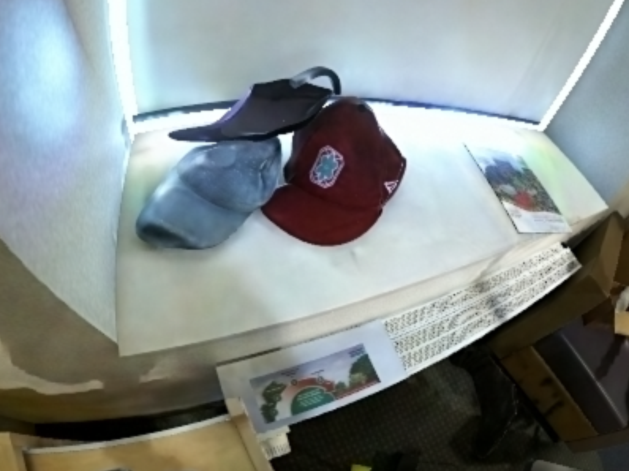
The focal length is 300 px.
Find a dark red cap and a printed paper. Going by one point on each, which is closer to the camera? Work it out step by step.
Dark red cap: pixel (340, 198), depth ≈ 41.8 cm
Printed paper: pixel (500, 165), depth ≈ 66.1 cm
Compare the depths: 41.8 < 66.1
Closer: dark red cap
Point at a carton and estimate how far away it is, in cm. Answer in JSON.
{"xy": [621, 301], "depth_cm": 74.9}
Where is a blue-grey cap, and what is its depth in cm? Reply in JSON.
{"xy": [233, 187], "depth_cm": 36.0}
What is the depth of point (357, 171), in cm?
43.7
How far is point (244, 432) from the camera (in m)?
0.288
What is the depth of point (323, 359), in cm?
46.1
